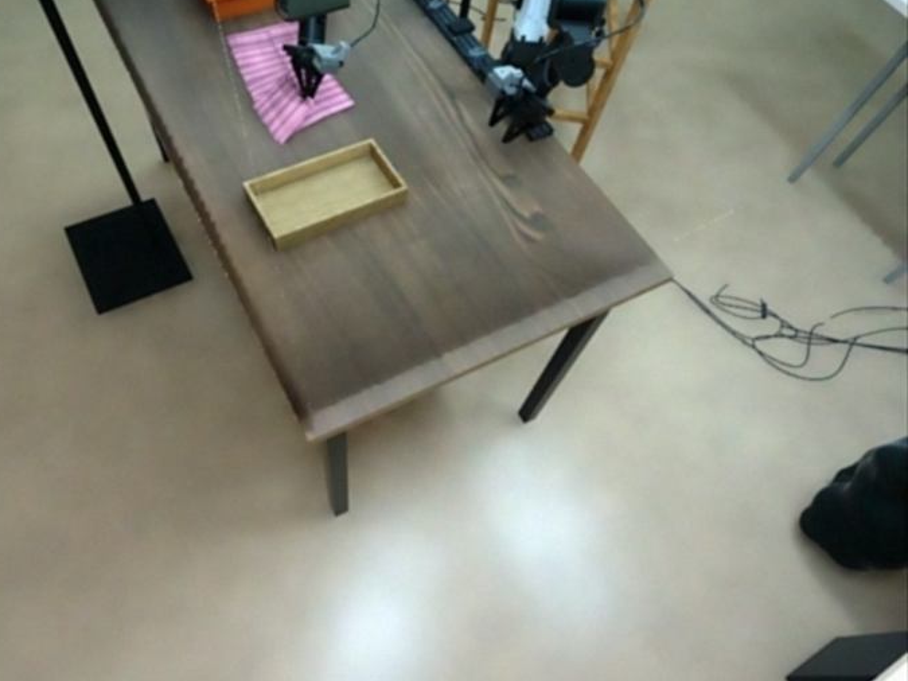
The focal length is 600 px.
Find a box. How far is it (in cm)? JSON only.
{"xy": [288, 207], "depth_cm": 124.3}
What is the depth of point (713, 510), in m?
1.804
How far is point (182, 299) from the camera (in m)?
2.032
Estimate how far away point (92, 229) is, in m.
2.117
